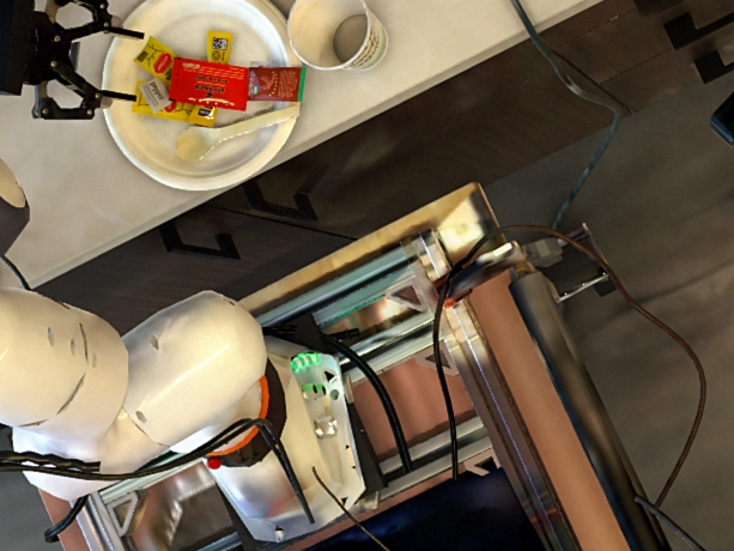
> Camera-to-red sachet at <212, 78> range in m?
2.19 metres
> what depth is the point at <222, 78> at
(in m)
2.19 metres
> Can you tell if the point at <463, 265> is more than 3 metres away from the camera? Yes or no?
No
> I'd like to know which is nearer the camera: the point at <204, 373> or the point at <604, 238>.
The point at <204, 373>
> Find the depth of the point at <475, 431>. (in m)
2.14 metres
